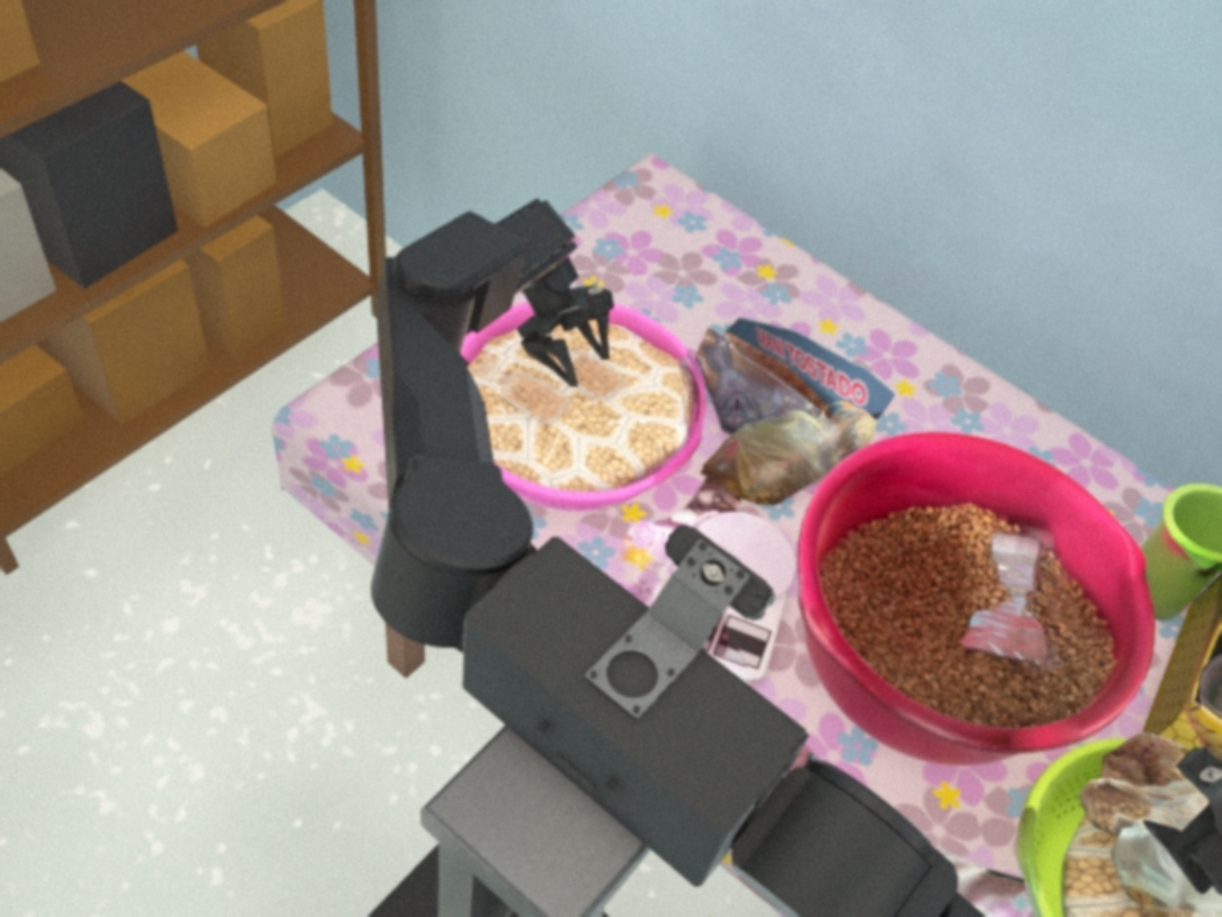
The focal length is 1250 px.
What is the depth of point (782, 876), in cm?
89.7
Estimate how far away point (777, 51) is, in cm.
202.6
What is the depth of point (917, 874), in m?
0.910
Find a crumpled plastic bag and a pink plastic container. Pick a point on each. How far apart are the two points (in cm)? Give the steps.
Crumpled plastic bag: at (764, 454), depth: about 168.8 cm
Pink plastic container: at (637, 327), depth: about 175.1 cm
Offset across the image: about 24.7 cm
Depth offset = 175.1 - 168.8 = 6.3 cm
Straight-line distance = sqrt(offset across the image^2 + depth offset^2) = sqrt(24.7^2 + 6.3^2) = 25.5 cm
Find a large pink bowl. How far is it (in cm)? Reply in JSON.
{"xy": [1066, 527], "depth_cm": 156.3}
